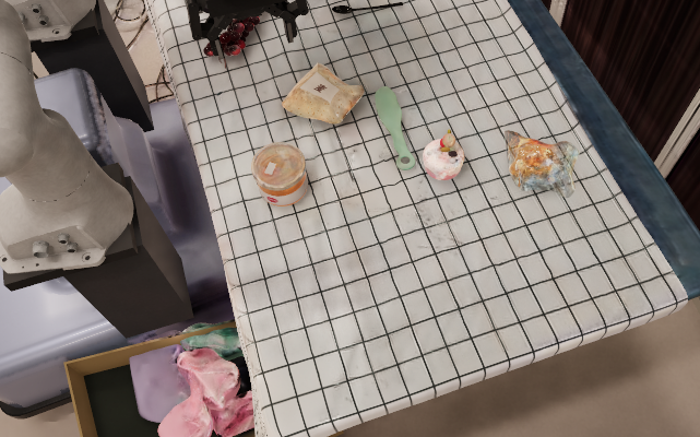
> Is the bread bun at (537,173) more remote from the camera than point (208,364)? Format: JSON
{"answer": false}
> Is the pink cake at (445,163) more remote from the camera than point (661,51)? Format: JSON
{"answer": false}
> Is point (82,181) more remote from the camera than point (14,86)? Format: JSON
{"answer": true}
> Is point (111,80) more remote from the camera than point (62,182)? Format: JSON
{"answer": true}
